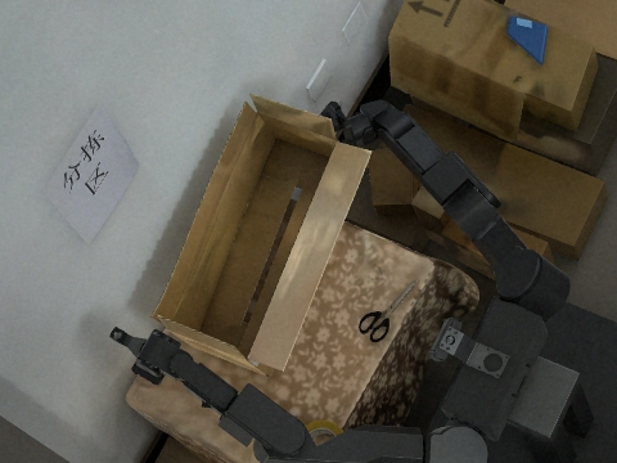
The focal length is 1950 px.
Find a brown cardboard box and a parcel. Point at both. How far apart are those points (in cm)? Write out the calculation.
Brown cardboard box: pixel (205, 301), depth ≈ 447.5 cm
Parcel: pixel (594, 135), depth ≈ 471.3 cm
Gap in the image plane ≈ 101.0 cm
Depth gap = 471.3 - 447.5 = 23.8 cm
Total distance = sqrt(gap in the image plane^2 + depth gap^2) = sqrt(101.0^2 + 23.8^2) = 103.8 cm
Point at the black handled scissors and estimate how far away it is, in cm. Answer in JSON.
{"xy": [397, 301], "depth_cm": 441.7}
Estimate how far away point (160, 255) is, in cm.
436.8
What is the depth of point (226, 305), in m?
4.496
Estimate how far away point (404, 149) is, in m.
4.439
